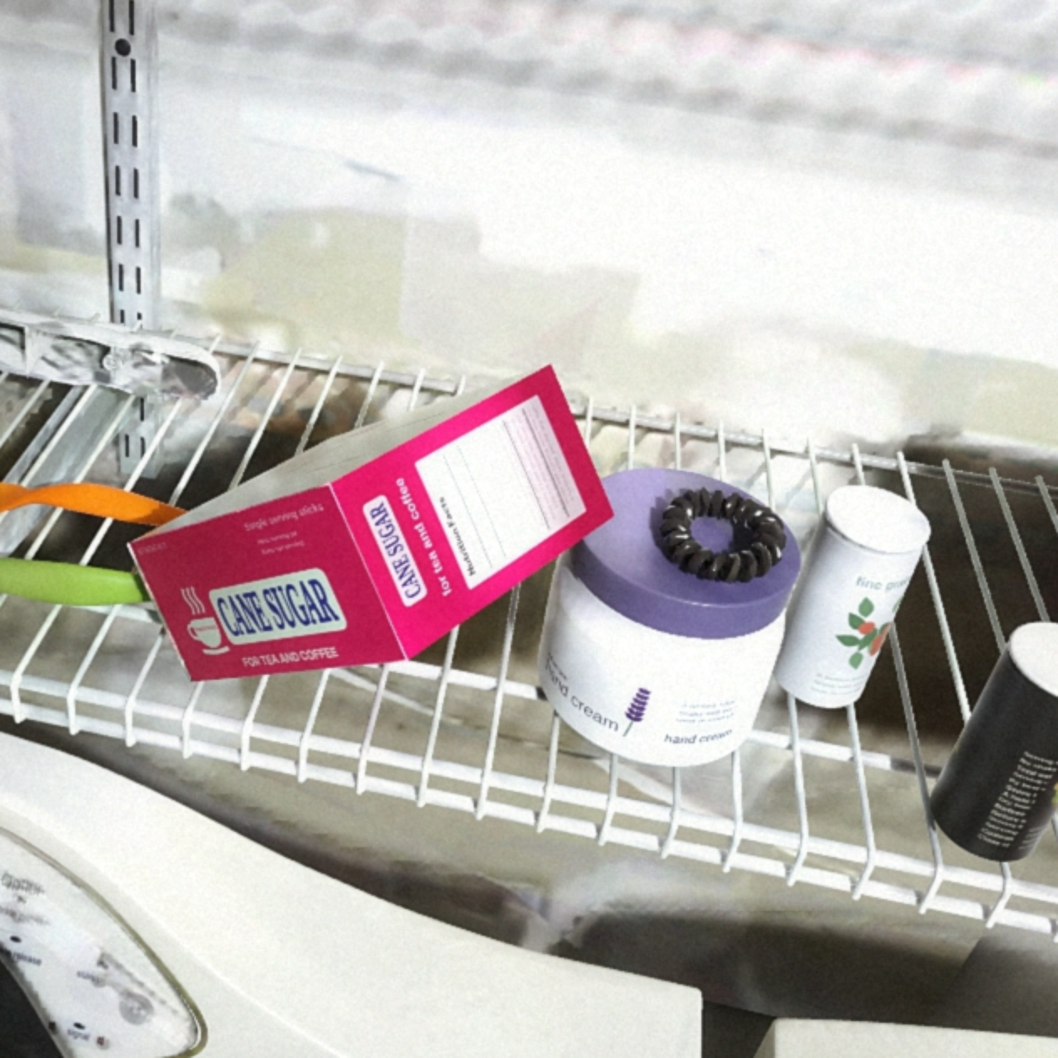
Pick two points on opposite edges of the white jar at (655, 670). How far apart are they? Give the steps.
Physical span: about 9.1 cm
Edges: (540, 639), (761, 700)
Span in pixels = sqrt((761 - 540)^2 + (700 - 639)^2) = 229 px
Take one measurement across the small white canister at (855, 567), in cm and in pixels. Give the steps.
Physical span: about 9.9 cm
Edges: (799, 699), (888, 492)
Span in pixels = sqrt((888 - 799)^2 + (699 - 492)^2) = 225 px
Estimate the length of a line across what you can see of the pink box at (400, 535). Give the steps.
Physical span: about 18.8 cm
Edges: (169, 638), (588, 452)
Span in pixels = sqrt((588 - 169)^2 + (638 - 452)^2) = 458 px
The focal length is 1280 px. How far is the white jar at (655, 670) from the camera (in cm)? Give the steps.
Depth = focal length * physical span / span in pixels = 1280 * 9.1 / 229 = 50.9 cm
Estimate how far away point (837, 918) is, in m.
0.996
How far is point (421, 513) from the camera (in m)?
0.438
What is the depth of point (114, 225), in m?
0.757
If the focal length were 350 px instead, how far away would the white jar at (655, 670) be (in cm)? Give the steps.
Depth = focal length * physical span / span in pixels = 350 * 9.1 / 229 = 13.9 cm
